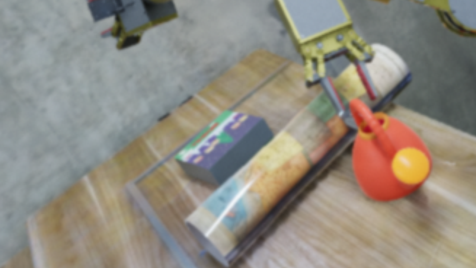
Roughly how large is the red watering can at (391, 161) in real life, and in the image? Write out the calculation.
True size ≈ 13.5 cm
Edges: (382, 112), (399, 197)
Apparent size = √((399 − 382)² + (197 − 112)²) = 87 px
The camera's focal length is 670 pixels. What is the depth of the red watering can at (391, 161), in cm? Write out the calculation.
Depth = focal length × true size ÷ apparent size = 670 × 13.5 ÷ 87 = 104.0 cm
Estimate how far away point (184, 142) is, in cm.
157.4
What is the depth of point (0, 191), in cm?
162.3
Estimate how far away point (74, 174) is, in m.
1.693
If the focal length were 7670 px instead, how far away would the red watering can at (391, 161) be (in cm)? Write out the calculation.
Depth = focal length × true size ÷ apparent size = 7670 × 13.5 ÷ 87 = 1190.2 cm
